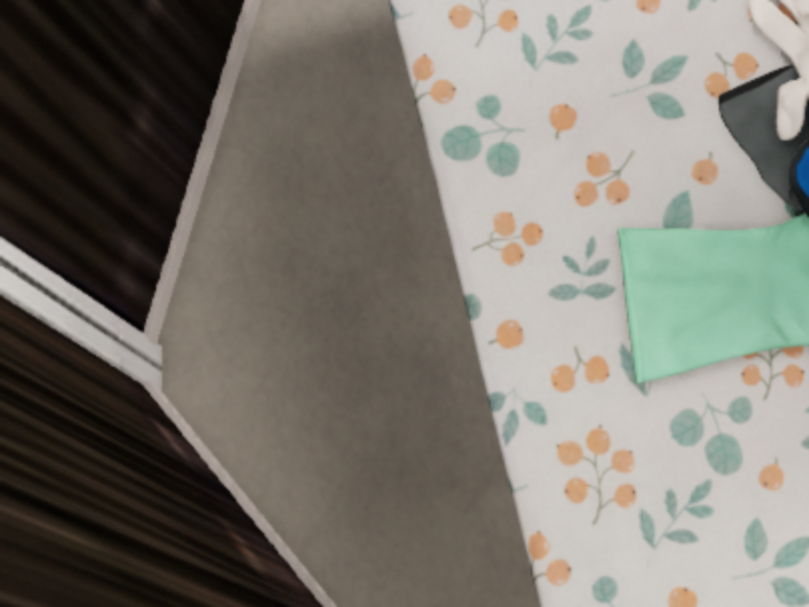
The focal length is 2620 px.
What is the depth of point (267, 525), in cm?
289.7
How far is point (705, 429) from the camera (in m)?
2.163
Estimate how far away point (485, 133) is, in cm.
224.7
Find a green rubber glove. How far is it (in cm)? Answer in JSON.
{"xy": [713, 305], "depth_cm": 217.9}
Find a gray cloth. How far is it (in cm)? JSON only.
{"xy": [755, 131], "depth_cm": 221.4}
